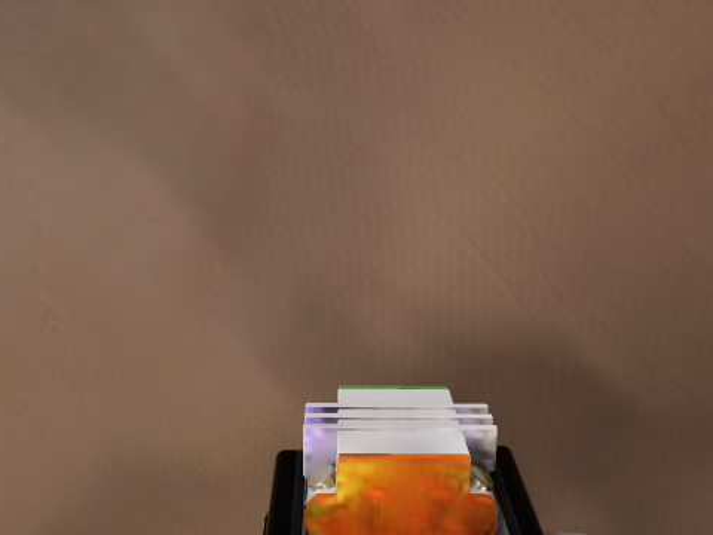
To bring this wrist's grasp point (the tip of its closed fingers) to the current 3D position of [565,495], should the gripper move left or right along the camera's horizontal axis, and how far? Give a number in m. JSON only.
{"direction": "right", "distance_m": 0.056}

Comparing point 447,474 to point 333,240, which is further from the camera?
point 333,240

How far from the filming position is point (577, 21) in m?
0.184

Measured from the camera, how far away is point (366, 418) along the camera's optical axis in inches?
5.55

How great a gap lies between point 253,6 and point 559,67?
8.0 cm

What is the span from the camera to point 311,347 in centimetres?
20.7

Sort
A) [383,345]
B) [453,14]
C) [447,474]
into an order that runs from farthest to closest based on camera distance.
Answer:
[383,345] > [453,14] > [447,474]

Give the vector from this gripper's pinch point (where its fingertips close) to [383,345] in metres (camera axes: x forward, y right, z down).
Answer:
(0.052, 0.000, -0.024)

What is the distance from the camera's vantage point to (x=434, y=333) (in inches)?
8.16

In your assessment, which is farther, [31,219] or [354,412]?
[31,219]

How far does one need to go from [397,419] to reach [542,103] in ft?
0.316

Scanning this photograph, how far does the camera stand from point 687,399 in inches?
8.47

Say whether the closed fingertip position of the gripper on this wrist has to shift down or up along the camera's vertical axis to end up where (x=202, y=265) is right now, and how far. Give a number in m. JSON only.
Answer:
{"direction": "up", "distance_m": 0.047}

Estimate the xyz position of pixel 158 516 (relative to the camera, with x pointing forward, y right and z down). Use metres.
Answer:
(0.223, -0.061, 0.077)

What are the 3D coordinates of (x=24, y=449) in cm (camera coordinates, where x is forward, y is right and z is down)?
(21.6, -10.0, 5.5)

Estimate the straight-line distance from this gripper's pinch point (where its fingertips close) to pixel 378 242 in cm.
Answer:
6.9

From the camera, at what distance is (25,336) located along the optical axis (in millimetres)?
206

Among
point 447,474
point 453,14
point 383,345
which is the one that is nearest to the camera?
point 447,474

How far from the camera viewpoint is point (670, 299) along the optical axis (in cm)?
20.6

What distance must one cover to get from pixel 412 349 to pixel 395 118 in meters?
0.066

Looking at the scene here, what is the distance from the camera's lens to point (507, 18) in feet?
0.602

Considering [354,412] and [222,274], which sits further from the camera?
[222,274]

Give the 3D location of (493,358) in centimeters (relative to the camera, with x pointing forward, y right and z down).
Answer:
(21.0, 4.0, 2.7)

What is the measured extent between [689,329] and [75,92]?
181mm

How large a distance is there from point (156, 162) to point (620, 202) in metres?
0.126

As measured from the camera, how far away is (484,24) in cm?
18.4

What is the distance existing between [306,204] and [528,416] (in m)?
0.091
